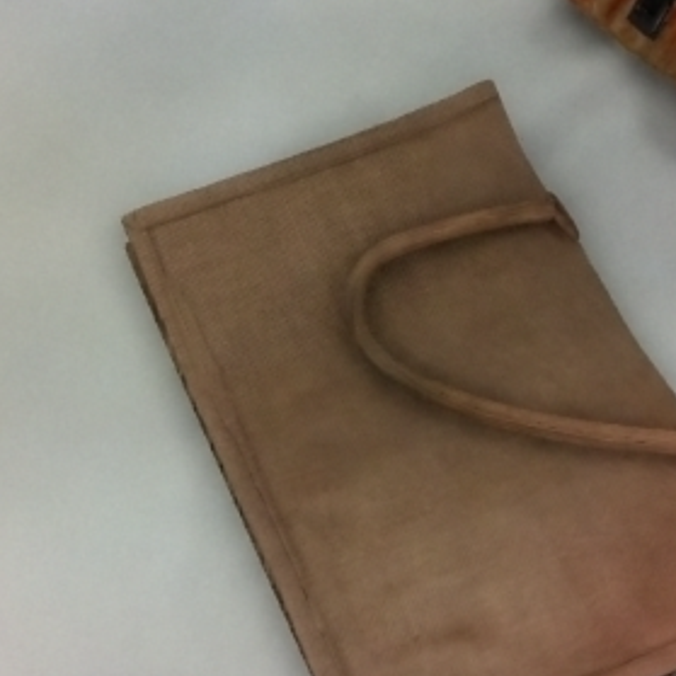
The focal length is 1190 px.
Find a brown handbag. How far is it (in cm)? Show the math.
Pixel: (476, 493)
Edges: (239, 515), (636, 340)
Size in pixels = sqrt((636 - 239)**2 + (515 - 340)**2) = 434 px
Physical size ~ 25.6 cm
Depth = focal length * physical size / size in pixels = 1190 * 25.6 / 434 = 70.2 cm
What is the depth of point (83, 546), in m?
0.68
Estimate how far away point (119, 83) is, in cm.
82.8
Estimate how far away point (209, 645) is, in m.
0.65
